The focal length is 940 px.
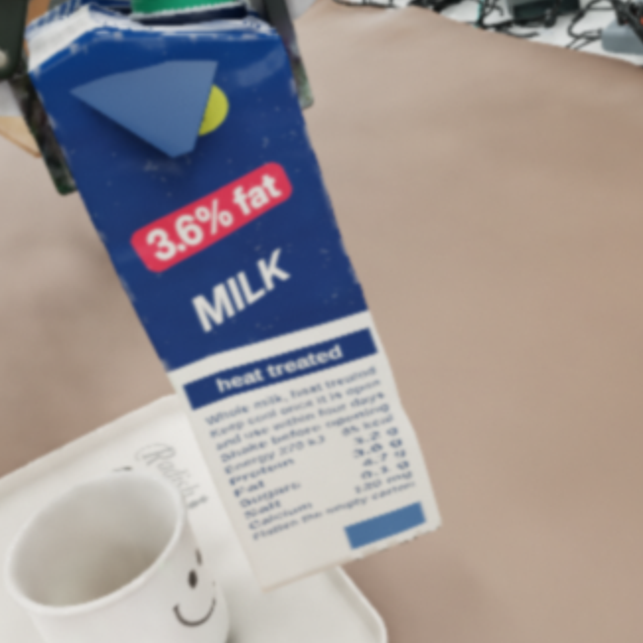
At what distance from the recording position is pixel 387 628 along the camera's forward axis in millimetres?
484

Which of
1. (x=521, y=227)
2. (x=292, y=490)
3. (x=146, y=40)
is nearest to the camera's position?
(x=146, y=40)

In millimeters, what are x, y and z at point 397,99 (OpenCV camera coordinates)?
(90, -264, 1126)

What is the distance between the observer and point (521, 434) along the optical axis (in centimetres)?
58.2

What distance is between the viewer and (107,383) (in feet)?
2.48

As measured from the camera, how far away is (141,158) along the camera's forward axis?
262 millimetres

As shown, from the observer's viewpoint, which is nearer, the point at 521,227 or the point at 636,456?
the point at 636,456

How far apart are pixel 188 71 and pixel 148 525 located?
0.32m

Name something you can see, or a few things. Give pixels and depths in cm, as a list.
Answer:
- white cup [83,574]: 51.1 cm

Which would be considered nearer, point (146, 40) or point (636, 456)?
point (146, 40)

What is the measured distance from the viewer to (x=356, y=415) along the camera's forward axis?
1.048 ft

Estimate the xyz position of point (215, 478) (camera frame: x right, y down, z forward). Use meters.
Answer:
(-0.036, 0.053, 0.318)

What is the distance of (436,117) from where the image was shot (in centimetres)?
104.7

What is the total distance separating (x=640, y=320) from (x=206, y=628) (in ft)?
1.19

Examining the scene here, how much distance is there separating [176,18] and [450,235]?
572 millimetres

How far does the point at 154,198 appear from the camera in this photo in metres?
0.27

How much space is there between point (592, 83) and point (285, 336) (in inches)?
32.05

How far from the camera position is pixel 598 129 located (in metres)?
0.92
